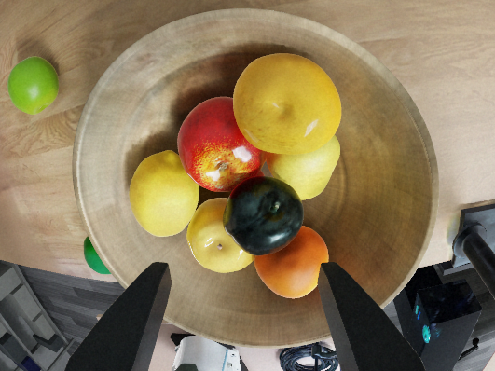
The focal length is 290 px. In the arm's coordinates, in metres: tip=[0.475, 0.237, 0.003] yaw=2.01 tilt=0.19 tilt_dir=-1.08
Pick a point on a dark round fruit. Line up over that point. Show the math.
Dark round fruit: pixel (270, 212)
Where the gripper would land: (263, 214)
Offset right in the picture: about 0.004 m
Offset up in the picture: about 0.000 m
Picture right, in the arm's axes = (cos(yaw), sin(yaw)) = (cos(2.01), sin(2.01)) = (-0.425, 0.905)
Picture up, in the arm's axes = (-sin(yaw), cos(yaw)) = (-0.905, -0.425)
Move = offset right * picture right + offset up * picture up = 0.004 * (-0.425, 0.905) + 0.000 * (-0.905, -0.425) = (-0.002, 0.004) m
New position = tip + move = (0.475, 0.237) + (-0.002, 0.004) = (0.473, 0.241) m
Distance to move = sqrt((-0.002)^2 + 0.004^2) = 0.004 m
Already lined up (within 0.02 m)? 0.004 < 0.02, so yes
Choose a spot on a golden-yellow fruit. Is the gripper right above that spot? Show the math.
Golden-yellow fruit: pixel (287, 106)
Where the gripper would land: (263, 214)
Offset right in the picture: about 0.014 m
Offset up in the picture: about 0.082 m
Picture right, in the arm's axes = (cos(yaw), sin(yaw)) = (cos(2.01), sin(2.01)) = (-0.425, 0.905)
Picture up, in the arm's axes = (-sin(yaw), cos(yaw)) = (-0.905, -0.425)
Move = offset right * picture right + offset up * picture up = 0.014 * (-0.425, 0.905) + 0.082 * (-0.905, -0.425) = (-0.080, -0.022) m
New position = tip + move = (0.475, 0.237) + (-0.080, -0.022) = (0.395, 0.215) m
Distance to move = sqrt((-0.080)^2 + (-0.022)^2) = 0.083 m
Lined up (within 0.02 m)? 0.083 >= 0.02, so no
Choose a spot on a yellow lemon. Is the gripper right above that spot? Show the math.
Yellow lemon: pixel (171, 209)
Where the gripper would land: (263, 214)
Offset right in the picture: about -0.082 m
Offset up in the picture: about -0.013 m
Picture right, in the arm's axes = (cos(yaw), sin(yaw)) = (cos(2.01), sin(2.01)) = (-0.425, 0.905)
Picture up, in the arm's axes = (-sin(yaw), cos(yaw)) = (-0.905, -0.425)
Move = offset right * picture right + offset up * picture up = -0.082 * (-0.425, 0.905) + (-0.013) * (-0.905, -0.425) = (0.047, -0.069) m
New position = tip + move = (0.475, 0.237) + (0.047, -0.069) = (0.522, 0.168) m
Distance to move = sqrt(0.047^2 + (-0.069)^2) = 0.083 m
Lined up (within 0.02 m)? 0.083 >= 0.02, so no
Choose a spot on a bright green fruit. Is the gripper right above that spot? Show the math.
Bright green fruit: pixel (28, 97)
Where the gripper would land: (263, 214)
Offset right in the picture: about -0.296 m
Offset up in the picture: about 0.087 m
Picture right, in the arm's axes = (cos(yaw), sin(yaw)) = (cos(2.01), sin(2.01)) = (-0.425, 0.905)
Picture up, in the arm's axes = (-sin(yaw), cos(yaw)) = (-0.905, -0.425)
Move = offset right * picture right + offset up * picture up = -0.296 * (-0.425, 0.905) + 0.087 * (-0.905, -0.425) = (0.047, -0.305) m
New position = tip + move = (0.475, 0.237) + (0.047, -0.305) = (0.522, -0.068) m
Distance to move = sqrt(0.047^2 + (-0.305)^2) = 0.309 m
Lined up (within 0.02 m)? 0.309 >= 0.02, so no
